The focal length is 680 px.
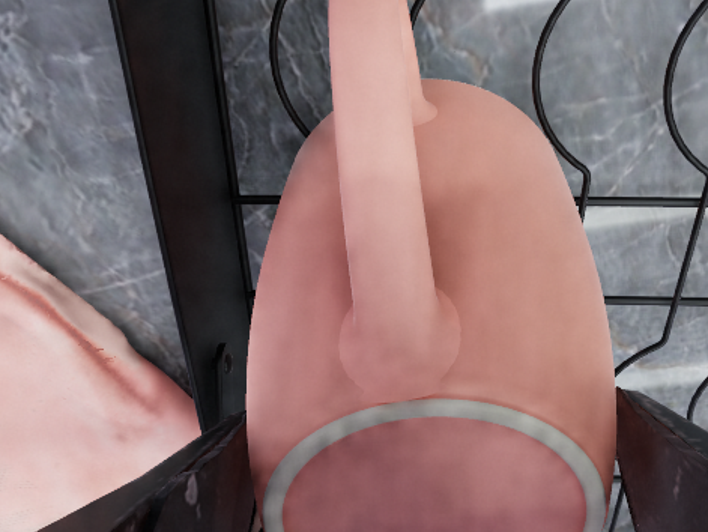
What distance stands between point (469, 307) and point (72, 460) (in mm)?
231

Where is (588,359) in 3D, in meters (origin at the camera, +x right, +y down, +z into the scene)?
(0.040, 0.016, 0.113)

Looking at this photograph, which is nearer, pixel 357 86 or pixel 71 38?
pixel 357 86

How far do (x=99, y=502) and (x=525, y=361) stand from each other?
0.209ft

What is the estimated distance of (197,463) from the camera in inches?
4.51

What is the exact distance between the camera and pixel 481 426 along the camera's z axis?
103 mm

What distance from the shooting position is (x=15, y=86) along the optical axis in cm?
21.9

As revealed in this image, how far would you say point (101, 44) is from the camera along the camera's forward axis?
0.681 ft

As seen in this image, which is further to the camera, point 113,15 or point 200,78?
point 200,78

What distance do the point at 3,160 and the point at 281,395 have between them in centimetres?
16.9

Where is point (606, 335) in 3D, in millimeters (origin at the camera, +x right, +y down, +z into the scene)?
(49, 13, 127)

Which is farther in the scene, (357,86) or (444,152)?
(444,152)

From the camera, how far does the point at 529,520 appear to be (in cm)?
11.5

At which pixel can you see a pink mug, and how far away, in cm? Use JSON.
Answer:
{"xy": [411, 311], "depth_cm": 10.3}

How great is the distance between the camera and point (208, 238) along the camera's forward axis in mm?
188

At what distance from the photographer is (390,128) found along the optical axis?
0.356 ft

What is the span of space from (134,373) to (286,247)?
0.511ft

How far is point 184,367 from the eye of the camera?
11.16 inches
